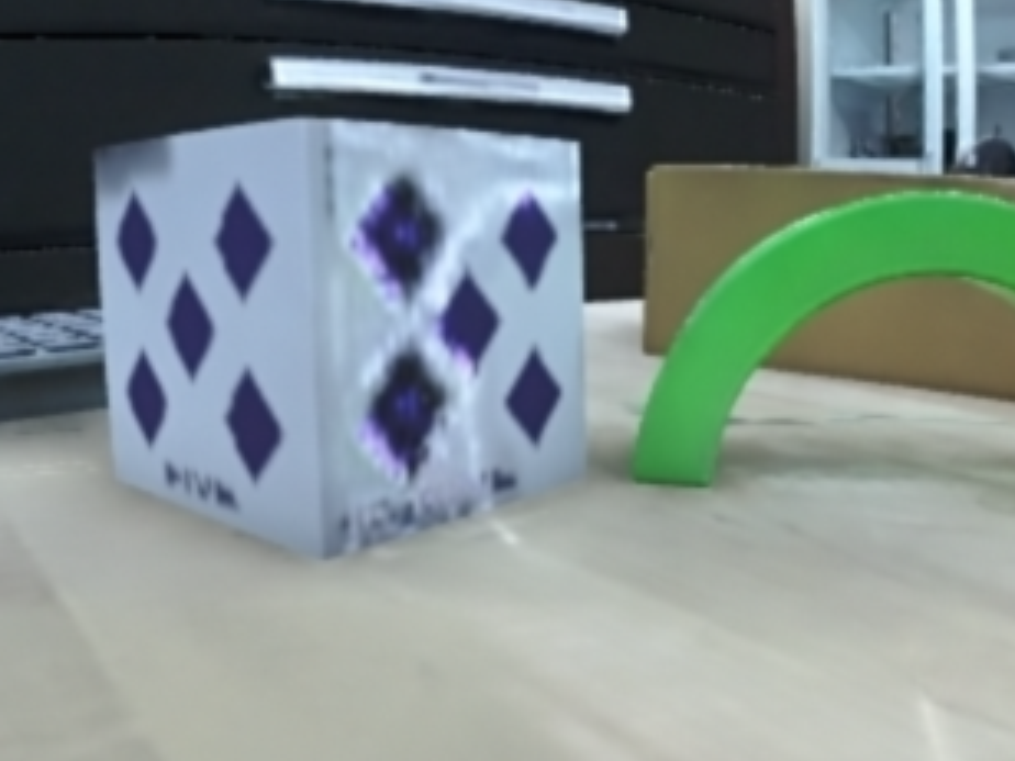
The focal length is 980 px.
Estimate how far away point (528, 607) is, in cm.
15.3
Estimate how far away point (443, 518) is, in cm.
19.4
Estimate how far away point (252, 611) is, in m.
0.152
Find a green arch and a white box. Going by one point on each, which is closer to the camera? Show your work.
Green arch: at (673, 433), depth ≈ 21.5 cm
White box: at (252, 334), depth ≈ 17.8 cm
Depths: 17.8 < 21.5
Closer to the camera: white box
